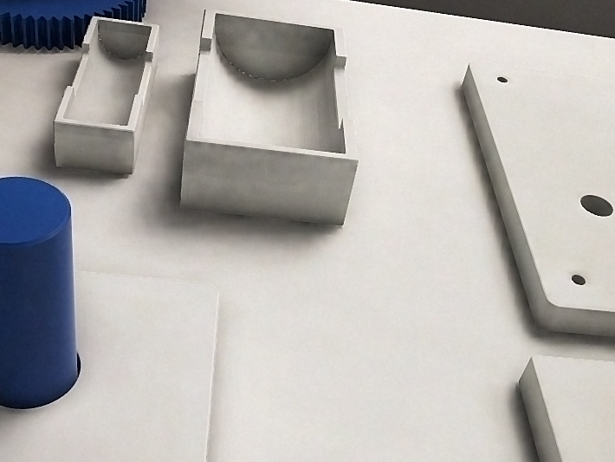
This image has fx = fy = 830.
Estimate the camera's range to the blue cylinder peg at pixel <9, 224>.
1) 11.8 cm 2) 19.2 cm
1
Estimate the camera's range to the point at <141, 66>.
1) 15.1 cm 2) 24.0 cm 3) 38.3 cm
2
Estimate the camera's range to the point at <521, 244>.
1) 9.6 cm 2) 20.5 cm
2
Estimate the camera's range to the point at <261, 19>.
1) 23.9 cm 2) 11.0 cm 3) 5.0 cm 4) 2.3 cm
1
Estimate the camera's range to the point at <583, 421>.
1) 16.0 cm 2) 47.9 cm 3) 27.7 cm 4) 82.7 cm
1
Estimate the camera's range to the point at <298, 203>.
1) 13.6 cm 2) 20.2 cm
2
Along the viewing direction, how far away is the point at <387, 397>?
1) 24.1 cm 2) 34.7 cm 3) 11.7 cm 4) 16.8 cm
4
distance from the blue cylinder peg at pixel <9, 224> to the point at <298, 203>?
1) 9.3 cm 2) 13.3 cm
1
